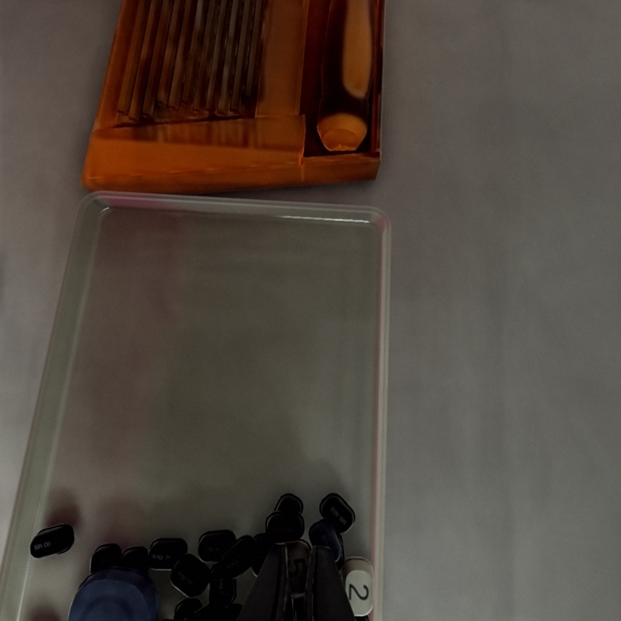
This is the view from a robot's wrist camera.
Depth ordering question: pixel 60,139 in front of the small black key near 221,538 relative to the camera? no
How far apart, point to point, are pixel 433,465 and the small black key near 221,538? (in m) approx. 0.057 m
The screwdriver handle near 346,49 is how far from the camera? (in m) approx. 0.106 m
